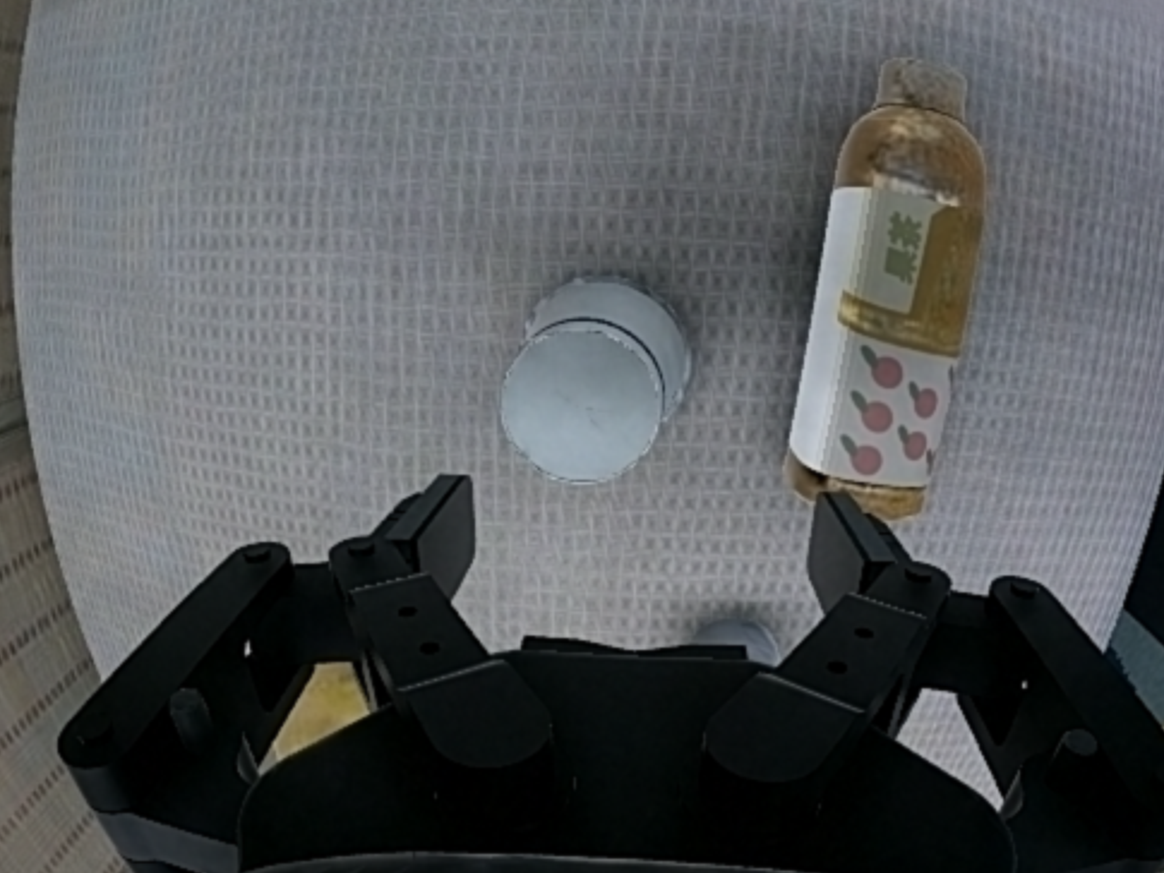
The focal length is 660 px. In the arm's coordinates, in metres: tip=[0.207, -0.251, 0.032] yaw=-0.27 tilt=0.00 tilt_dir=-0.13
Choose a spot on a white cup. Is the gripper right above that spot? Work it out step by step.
White cup: at (613, 384)
Going straight down, the gripper lands at: (646, 442)
Gap right in the picture ≈ -0.011 m
Gap up in the picture ≈ 0.019 m
Picture right, in the arm's axes = (cos(yaw), sin(yaw)) = (cos(-0.27), sin(-0.27)) = (0.964, -0.267)
Picture up, in the arm's axes = (-sin(yaw), cos(yaw)) = (0.267, 0.964)
Move = gap right × picture right + gap up × picture up = -0.011 × (0.964, -0.267) + 0.019 × (0.267, 0.964) = (-0.006, 0.021) m
Target = tip + move = (0.207, -0.251) + (-0.006, 0.021) = (0.201, -0.230) m
Length of the move = √((-0.006)² + 0.021²) = 0.022 m
Lined up (within 0.02 m)? 0.022 ≥ 0.02, so no
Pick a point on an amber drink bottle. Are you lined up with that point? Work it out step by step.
Amber drink bottle: at (891, 236)
Going straight down, the gripper lands at: (646, 442)
Gap right in the picture ≈ 0.082 m
Gap up in the picture ≈ 0.071 m
Picture right, in the arm's axes = (cos(yaw), sin(yaw)) = (cos(-0.27), sin(-0.27)) = (0.964, -0.267)
Picture up, in the arm's axes = (-sin(yaw), cos(yaw)) = (0.267, 0.964)
Move = gap right × picture right + gap up × picture up = 0.082 × (0.964, -0.267) + 0.071 × (0.267, 0.964) = (0.098, 0.047) m
Target = tip + move = (0.207, -0.251) + (0.098, 0.047) = (0.305, -0.204) m
Length of the move = √(0.098² + 0.047²) = 0.109 m
Lined up (within 0.02 m)? 0.109 ≥ 0.02, so no
